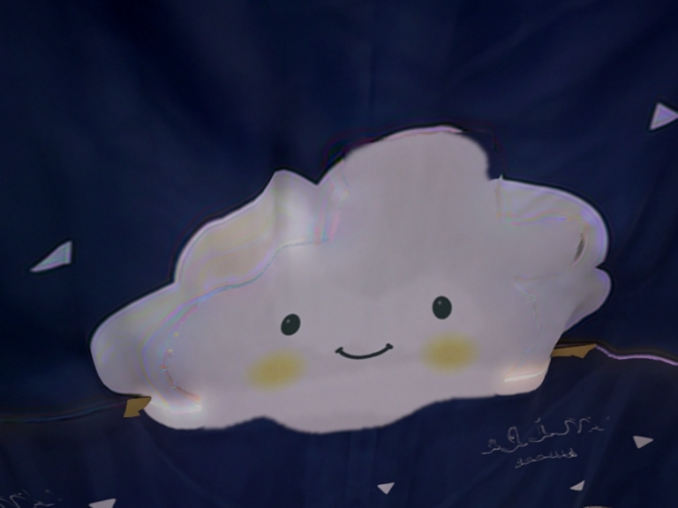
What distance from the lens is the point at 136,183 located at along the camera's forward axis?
402mm

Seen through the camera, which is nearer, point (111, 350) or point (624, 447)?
point (111, 350)

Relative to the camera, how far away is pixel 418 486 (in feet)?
2.319

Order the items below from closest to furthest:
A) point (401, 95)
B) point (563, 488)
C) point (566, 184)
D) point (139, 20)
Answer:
point (139, 20) → point (401, 95) → point (566, 184) → point (563, 488)

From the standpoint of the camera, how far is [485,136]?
16.80 inches

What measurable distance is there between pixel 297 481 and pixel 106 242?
36.7 centimetres

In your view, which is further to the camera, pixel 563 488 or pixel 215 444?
pixel 563 488

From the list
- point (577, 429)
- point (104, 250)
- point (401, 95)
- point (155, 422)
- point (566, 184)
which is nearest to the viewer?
point (401, 95)

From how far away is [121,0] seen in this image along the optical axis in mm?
335

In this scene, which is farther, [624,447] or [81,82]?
[624,447]

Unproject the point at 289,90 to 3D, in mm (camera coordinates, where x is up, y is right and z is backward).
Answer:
(106, -32, -395)

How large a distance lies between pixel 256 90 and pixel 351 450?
0.416 metres

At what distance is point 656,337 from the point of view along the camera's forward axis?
24.75 inches

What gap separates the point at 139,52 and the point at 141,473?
0.431 m

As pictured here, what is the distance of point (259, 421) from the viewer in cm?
58.6

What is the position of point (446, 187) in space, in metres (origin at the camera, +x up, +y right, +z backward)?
(0.050, 0.080, -0.458)

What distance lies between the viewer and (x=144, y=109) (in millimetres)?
375

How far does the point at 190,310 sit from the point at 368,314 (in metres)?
0.153

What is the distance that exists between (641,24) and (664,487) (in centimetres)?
63.1

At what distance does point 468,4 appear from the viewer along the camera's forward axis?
35.7 cm

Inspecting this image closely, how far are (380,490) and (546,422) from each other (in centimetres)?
20.4

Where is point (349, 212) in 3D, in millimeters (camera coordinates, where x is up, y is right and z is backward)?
(31, 8, -459)

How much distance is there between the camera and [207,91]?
0.367 m
